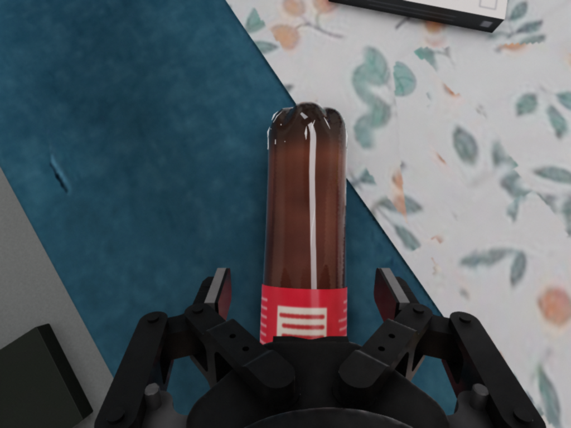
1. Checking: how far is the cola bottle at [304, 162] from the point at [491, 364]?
About 146 mm.
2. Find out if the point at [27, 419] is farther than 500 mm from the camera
Yes.
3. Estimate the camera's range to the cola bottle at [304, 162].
About 220 mm.
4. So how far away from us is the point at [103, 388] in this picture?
About 939 mm.
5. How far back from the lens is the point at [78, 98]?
About 286 mm.
